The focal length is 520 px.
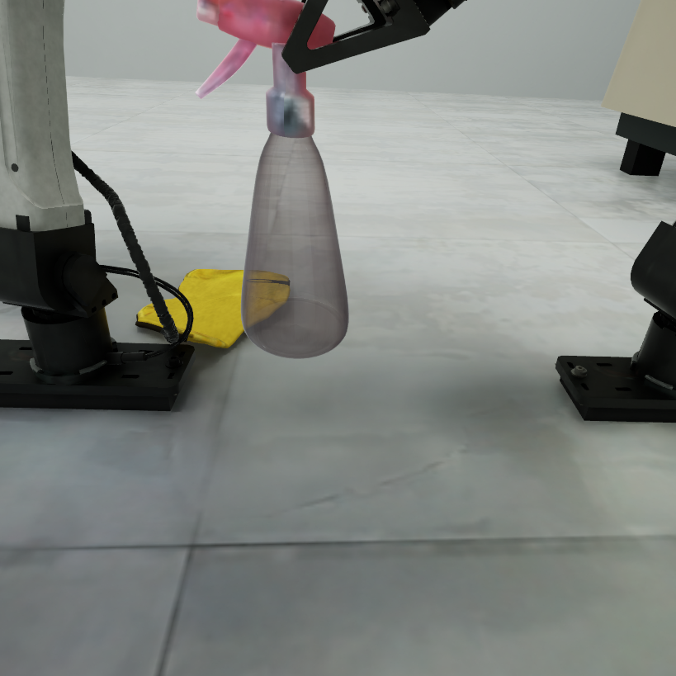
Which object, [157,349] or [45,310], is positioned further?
[157,349]

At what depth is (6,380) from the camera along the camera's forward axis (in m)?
0.461

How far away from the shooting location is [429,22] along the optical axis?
273mm

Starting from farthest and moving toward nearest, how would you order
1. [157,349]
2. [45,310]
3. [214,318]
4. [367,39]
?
[214,318], [157,349], [45,310], [367,39]

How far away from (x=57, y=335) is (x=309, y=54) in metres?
0.307

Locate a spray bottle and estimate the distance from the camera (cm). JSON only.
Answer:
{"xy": [281, 279], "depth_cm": 35.9}

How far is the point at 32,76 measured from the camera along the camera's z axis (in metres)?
0.350

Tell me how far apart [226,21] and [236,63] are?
22 mm

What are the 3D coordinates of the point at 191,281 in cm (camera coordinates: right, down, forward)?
(-18.6, -7.3, 66.1)

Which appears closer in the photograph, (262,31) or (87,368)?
(262,31)

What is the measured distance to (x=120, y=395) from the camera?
462 mm

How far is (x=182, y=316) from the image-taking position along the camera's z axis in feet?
1.938

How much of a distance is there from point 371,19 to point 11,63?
238 mm

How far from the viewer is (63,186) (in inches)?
15.39

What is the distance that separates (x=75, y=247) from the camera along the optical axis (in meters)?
0.410

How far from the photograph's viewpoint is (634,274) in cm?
45.3

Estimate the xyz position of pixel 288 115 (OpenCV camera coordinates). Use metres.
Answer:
(-0.030, -0.136, 0.306)

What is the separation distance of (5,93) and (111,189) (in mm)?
111
